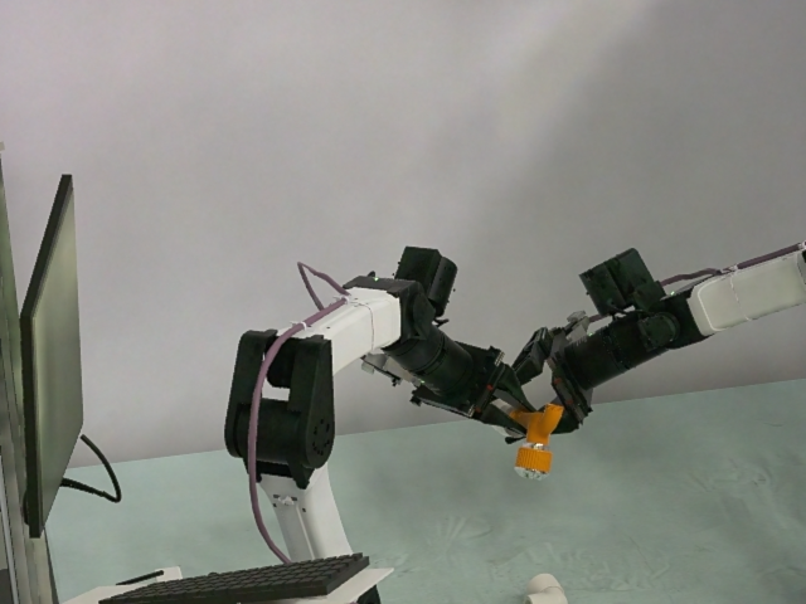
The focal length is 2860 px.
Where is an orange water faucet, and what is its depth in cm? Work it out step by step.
Location: (534, 447)
Opposite edges: (522, 476), (536, 412)
Span in pixels = √((536 - 522)² + (476 - 412)²) = 66 px
Physical span ≈ 7.1 cm
Depth = focal length × physical span / span in pixels = 2860 × 7.1 / 66 = 307.7 cm
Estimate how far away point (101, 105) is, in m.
3.565
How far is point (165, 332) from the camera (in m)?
3.677
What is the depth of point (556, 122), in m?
3.678
